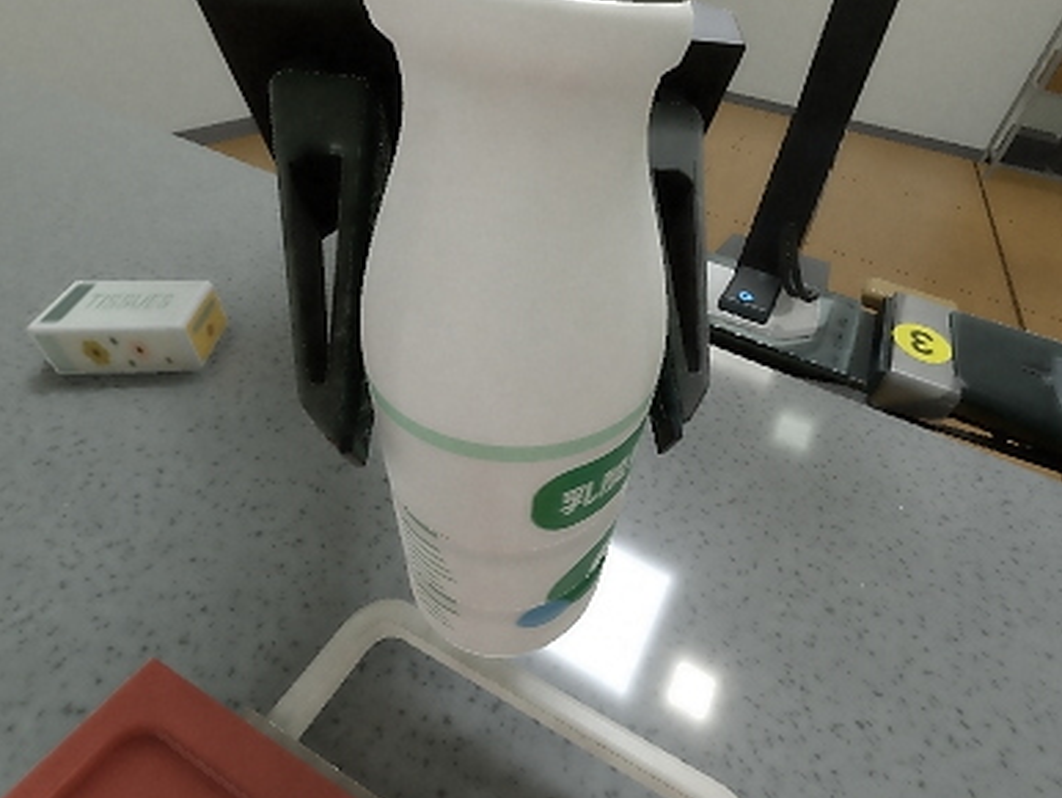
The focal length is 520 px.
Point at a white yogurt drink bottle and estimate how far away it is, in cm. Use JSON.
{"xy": [518, 353], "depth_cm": 6.5}
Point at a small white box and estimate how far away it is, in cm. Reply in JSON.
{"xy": [127, 331], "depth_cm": 29.6}
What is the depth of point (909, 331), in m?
0.473
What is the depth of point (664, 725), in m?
0.207
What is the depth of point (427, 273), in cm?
6.3
